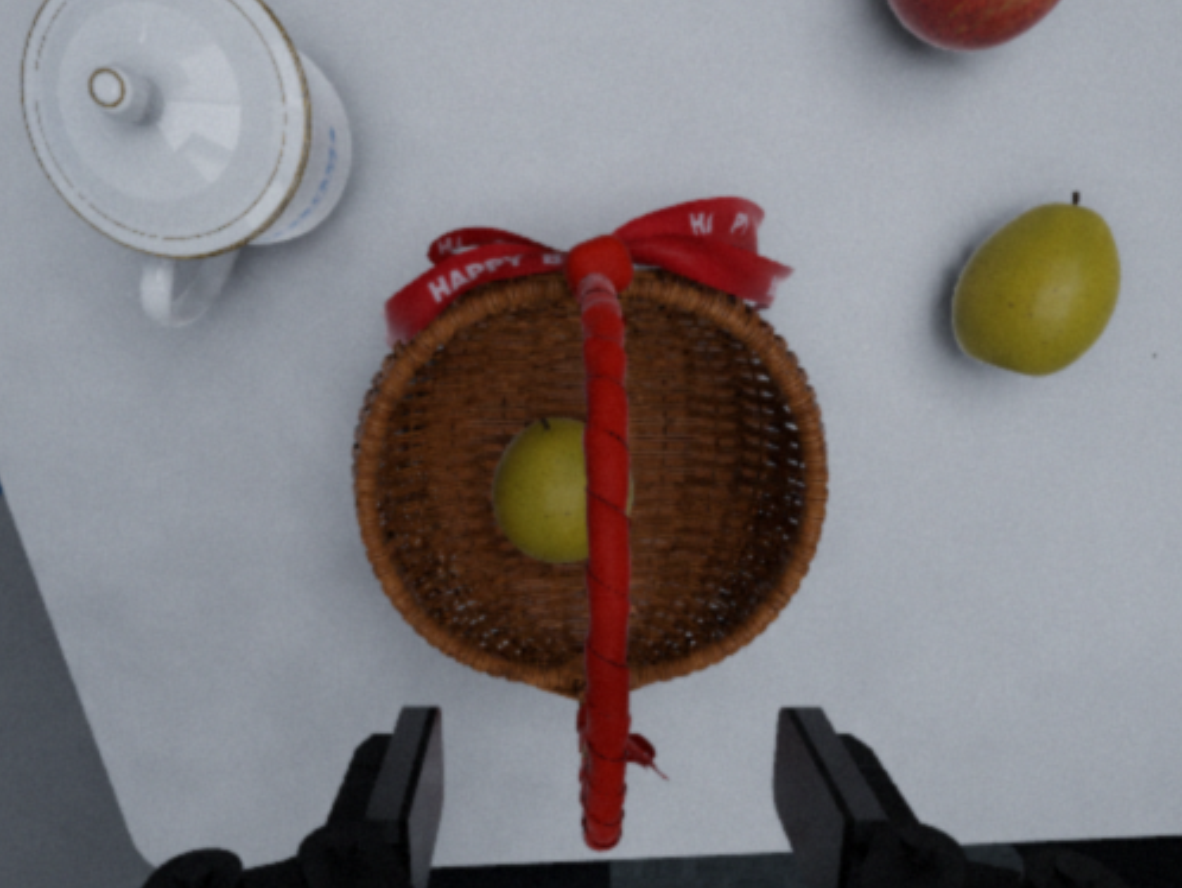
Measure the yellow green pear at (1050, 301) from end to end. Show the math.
True size ≈ 5.9 cm
Edge pixels: (987, 238), (1094, 345)
Size in the image = √((1094 − 987)² + (345 − 238)²) = 151 px
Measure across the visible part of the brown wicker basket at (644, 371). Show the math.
True size ≈ 17.0 cm
Edge pixels: (368, 560), (825, 503)
Size in the image = √((825 − 368)² + (560 − 503)²) = 461 px
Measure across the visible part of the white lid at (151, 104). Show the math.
True size ≈ 9.0 cm
Edge pixels: (21, 104), (306, 104)
Size in the image = 306 − 21 = 285 px
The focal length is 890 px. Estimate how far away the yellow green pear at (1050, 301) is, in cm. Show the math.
Depth = focal length × true size ÷ size in the image = 890 × 5.9 ÷ 151 = 34.8 cm
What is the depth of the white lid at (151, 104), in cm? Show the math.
Depth = focal length × true size ÷ size in the image = 890 × 9.0 ÷ 285 = 28.1 cm
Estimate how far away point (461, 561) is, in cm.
40.5
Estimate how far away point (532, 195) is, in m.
0.39
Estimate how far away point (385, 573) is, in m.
0.34
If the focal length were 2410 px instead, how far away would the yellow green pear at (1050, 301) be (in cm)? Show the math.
Depth = focal length × true size ÷ size in the image = 2410 × 5.9 ÷ 151 = 94.2 cm
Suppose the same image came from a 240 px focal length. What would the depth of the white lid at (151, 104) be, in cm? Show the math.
Depth = focal length × true size ÷ size in the image = 240 × 9.0 ÷ 285 = 7.6 cm
